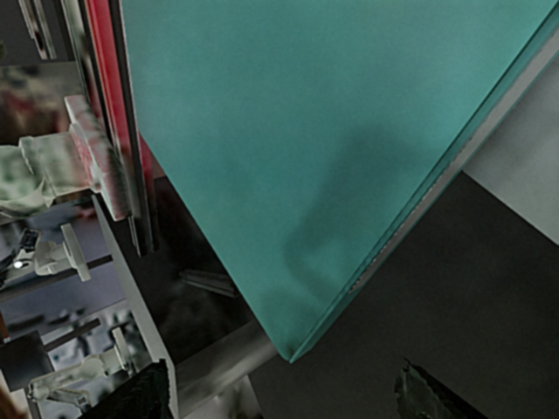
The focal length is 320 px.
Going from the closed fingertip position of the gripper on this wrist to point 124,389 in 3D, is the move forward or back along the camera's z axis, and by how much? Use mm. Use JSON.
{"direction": "back", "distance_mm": 20}

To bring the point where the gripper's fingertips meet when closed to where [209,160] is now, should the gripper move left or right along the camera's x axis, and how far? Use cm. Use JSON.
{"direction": "left", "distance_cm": 4.1}

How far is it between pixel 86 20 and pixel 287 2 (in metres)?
0.335

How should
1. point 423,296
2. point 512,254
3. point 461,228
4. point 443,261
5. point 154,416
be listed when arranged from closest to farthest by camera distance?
point 154,416, point 512,254, point 461,228, point 443,261, point 423,296

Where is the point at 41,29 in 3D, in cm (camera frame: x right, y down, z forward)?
(-52.9, -40.1, 71.3)

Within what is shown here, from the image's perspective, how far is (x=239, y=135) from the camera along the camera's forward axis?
0.143 metres

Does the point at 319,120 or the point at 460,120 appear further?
the point at 319,120

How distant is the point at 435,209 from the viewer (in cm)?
94.2

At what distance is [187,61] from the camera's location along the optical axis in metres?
0.163

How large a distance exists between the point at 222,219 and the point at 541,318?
95.9 centimetres

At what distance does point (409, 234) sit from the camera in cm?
104.5

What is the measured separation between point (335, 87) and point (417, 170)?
33mm

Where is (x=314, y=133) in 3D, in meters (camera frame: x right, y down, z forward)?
(0.011, -0.024, 0.104)

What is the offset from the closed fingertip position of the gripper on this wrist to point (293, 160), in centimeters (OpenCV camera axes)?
(0.4, -7.8, 0.5)

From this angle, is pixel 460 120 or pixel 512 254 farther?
pixel 512 254

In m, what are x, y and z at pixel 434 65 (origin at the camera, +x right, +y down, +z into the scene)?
(0.033, -0.030, 0.067)

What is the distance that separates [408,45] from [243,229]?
0.122 meters

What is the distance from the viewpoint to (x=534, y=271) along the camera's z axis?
78.3cm

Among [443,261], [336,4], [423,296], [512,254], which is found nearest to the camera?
[336,4]

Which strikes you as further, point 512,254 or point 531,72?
point 512,254

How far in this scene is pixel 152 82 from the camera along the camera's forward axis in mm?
216

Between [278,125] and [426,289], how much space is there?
1.100 meters

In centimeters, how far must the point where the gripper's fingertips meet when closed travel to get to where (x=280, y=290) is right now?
5.1

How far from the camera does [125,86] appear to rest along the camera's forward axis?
0.288m

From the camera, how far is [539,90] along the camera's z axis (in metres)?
0.070

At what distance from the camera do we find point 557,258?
0.735 meters

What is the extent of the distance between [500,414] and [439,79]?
130.2 cm
